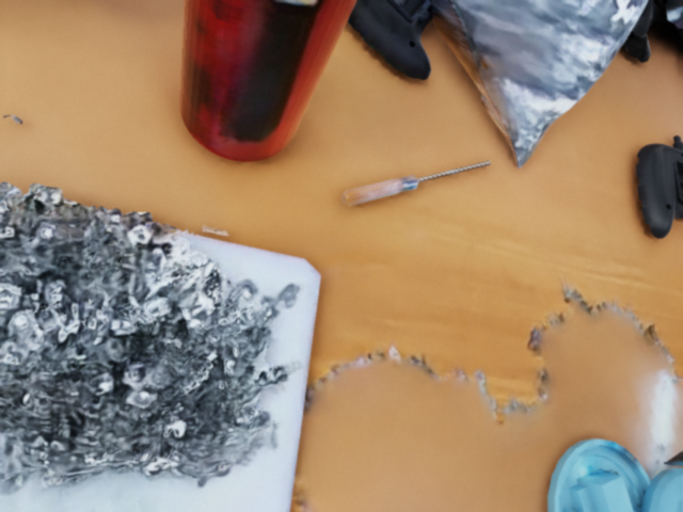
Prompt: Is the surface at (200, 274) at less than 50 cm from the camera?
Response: Yes.

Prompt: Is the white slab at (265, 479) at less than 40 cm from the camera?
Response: Yes.

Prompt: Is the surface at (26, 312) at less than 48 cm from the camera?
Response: Yes.

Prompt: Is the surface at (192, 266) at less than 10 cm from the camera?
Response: No.

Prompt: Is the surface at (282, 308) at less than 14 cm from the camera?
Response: No.

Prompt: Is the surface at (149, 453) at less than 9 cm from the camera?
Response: No.

